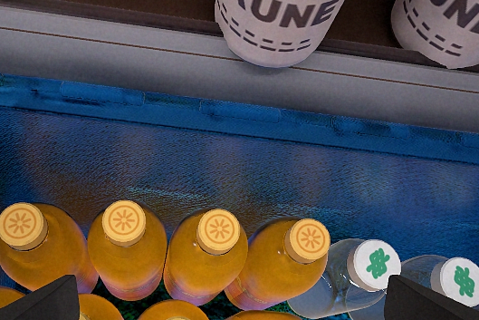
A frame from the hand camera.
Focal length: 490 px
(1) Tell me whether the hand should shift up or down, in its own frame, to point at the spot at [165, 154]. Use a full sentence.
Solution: In the gripper's own frame, pointing straight at the spot at [165, 154] requires the gripper to move down.
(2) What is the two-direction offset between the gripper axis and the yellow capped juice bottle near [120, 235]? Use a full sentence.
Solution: To line the gripper up with the yellow capped juice bottle near [120, 235] in its own frame, it should move 70mm left and 85mm down.
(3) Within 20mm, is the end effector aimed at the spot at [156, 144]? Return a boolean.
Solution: false
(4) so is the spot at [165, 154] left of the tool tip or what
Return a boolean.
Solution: true
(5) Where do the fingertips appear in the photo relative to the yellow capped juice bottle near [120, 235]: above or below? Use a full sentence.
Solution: In the photo, the fingertips are below the yellow capped juice bottle near [120, 235].
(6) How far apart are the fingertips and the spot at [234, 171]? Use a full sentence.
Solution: The Euclidean distance from the gripper fingertips to the spot at [234, 171] is 196mm.
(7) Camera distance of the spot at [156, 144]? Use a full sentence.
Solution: The camera's distance to the spot at [156, 144] comes out to 305mm.
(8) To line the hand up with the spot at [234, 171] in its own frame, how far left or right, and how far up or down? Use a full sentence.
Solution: To line the gripper up with the spot at [234, 171] in its own frame, it should move 8mm right and 44mm down.
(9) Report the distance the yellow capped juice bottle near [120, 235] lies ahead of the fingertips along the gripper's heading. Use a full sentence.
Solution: The axial distance from the jaws to the yellow capped juice bottle near [120, 235] is 177mm.
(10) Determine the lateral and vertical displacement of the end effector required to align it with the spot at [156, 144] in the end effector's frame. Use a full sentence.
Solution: In the end effector's frame, pointing the fingers straight at the spot at [156, 144] calls for a shift of 42mm left and 16mm down.
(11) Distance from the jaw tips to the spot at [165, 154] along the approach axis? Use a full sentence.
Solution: The gripper's remaining advance to be level with the spot at [165, 154] is 178mm.
